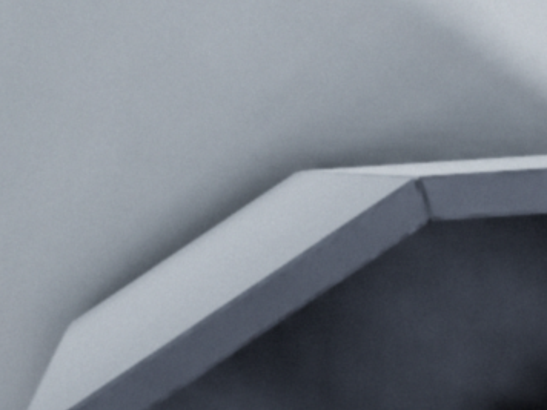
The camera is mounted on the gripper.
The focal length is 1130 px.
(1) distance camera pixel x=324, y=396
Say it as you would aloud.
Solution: thirteen centimetres
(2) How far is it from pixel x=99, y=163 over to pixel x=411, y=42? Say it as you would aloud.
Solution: four centimetres
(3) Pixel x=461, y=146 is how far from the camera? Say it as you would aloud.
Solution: fourteen centimetres
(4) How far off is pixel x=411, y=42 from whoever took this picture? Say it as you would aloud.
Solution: fourteen centimetres
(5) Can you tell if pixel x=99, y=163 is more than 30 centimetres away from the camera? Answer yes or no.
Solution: no
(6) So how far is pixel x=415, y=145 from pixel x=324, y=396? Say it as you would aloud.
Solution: three centimetres
